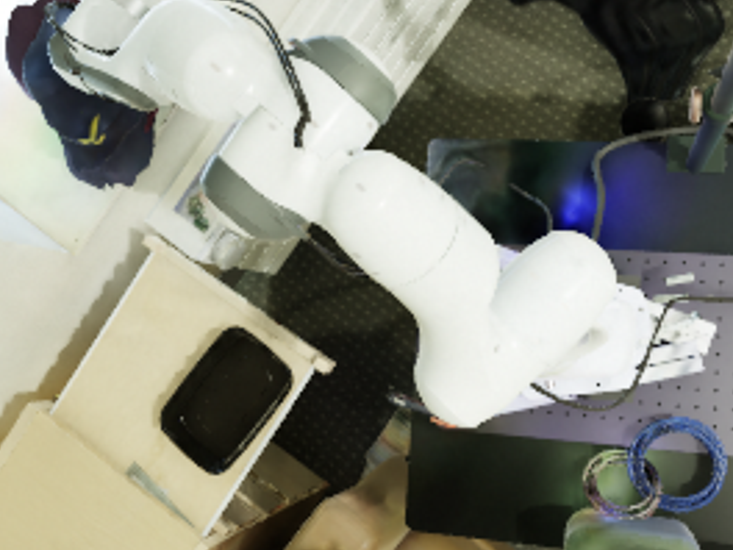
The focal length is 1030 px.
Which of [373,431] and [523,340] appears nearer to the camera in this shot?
[523,340]

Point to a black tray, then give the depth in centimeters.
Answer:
[234,387], 169.4 centimeters

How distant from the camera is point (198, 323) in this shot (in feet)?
5.639

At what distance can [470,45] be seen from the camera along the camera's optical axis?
7.720 ft

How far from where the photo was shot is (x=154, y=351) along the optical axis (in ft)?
5.688

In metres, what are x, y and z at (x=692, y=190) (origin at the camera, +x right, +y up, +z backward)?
(0.473, 0.123, -1.507)

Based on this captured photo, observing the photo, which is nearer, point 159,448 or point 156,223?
point 159,448

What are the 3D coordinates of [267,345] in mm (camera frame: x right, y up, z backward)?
(-162, -115, -1689)

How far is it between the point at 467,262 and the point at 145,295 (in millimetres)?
880

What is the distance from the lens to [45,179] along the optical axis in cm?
171.4

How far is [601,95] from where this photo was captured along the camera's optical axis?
2.281m

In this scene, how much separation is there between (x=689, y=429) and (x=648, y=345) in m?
0.159

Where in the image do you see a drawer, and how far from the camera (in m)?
[281, 470], 2.190 m

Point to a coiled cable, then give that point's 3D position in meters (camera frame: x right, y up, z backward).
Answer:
(623, 454), at (0.369, -0.257, -1.502)

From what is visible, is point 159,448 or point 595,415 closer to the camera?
point 595,415

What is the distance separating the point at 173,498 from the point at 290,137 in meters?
0.933

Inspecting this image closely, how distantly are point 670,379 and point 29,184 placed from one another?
3.512ft

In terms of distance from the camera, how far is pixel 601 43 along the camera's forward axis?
89.87 inches

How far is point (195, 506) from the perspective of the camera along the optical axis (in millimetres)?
1701

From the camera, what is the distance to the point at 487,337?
1063 mm
